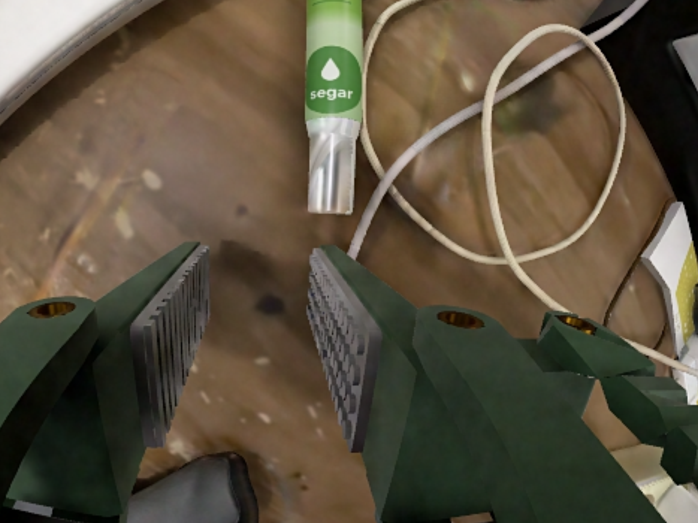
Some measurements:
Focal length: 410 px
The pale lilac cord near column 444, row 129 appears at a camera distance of 13.7 cm.
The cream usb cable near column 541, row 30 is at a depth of 11.9 cm.
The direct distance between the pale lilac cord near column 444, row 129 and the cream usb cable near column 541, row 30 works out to 5.4 cm.
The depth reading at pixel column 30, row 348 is 2.8 cm.
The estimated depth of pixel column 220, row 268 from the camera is 14.3 cm.
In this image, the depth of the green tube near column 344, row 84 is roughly 12.4 cm.
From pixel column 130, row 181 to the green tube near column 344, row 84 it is 8.3 cm.
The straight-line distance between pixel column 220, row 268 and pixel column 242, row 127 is 5.2 cm.
